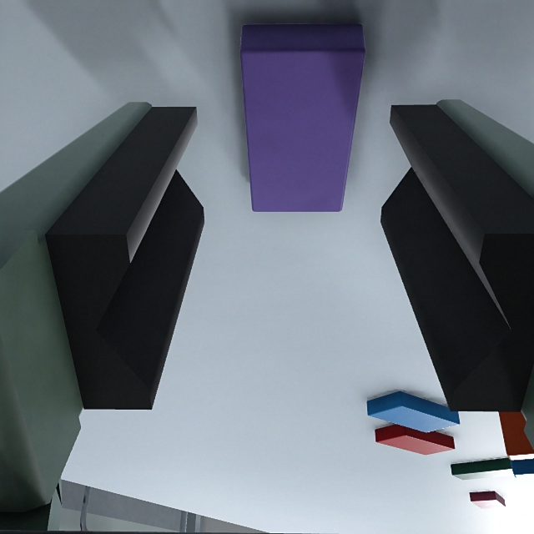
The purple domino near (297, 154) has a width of 2.0 centimeters.
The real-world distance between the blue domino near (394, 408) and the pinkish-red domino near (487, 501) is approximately 27.7 centimeters.
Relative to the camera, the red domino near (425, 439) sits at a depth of 30.2 centimeters.
